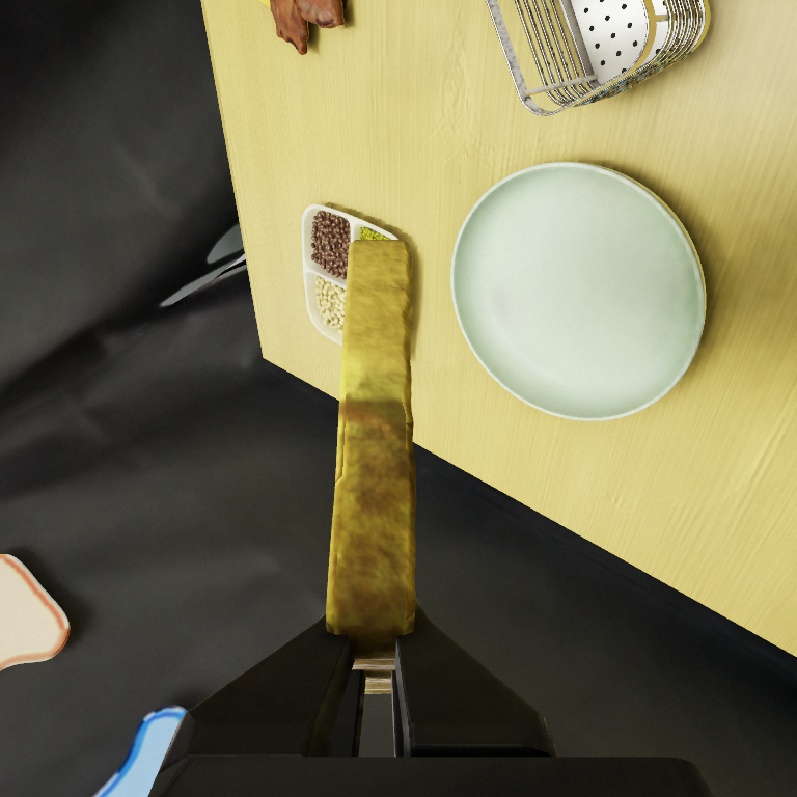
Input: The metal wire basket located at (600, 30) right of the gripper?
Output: yes
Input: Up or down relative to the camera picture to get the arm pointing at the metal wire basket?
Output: up
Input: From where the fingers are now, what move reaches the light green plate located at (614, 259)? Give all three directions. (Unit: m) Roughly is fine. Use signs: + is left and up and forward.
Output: -0.17, +0.06, +0.30
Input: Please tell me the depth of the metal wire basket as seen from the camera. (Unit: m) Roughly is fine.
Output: 0.35
